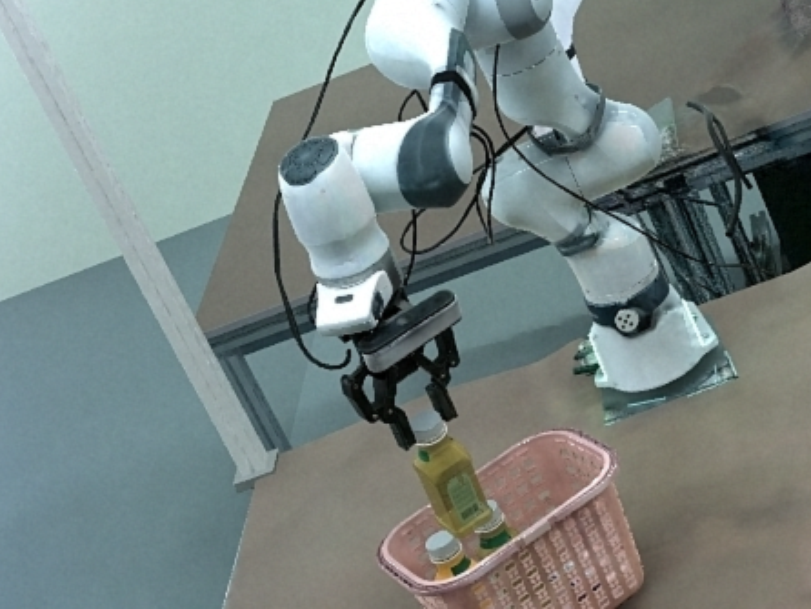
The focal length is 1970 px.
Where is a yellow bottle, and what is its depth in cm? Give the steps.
Pixel: (450, 459)
Edge pixels: (425, 493), (474, 472)
Apparent size = sqrt((474 - 425)^2 + (493 - 472)^2) = 53 px
Real size: about 6.4 cm
Depth = focal length * real size / apparent size = 1970 * 6.4 / 53 = 237.9 cm
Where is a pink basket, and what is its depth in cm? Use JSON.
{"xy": [564, 535], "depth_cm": 231.3}
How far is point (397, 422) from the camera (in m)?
2.209
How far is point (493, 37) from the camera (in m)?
2.440
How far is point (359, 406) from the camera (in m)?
2.172
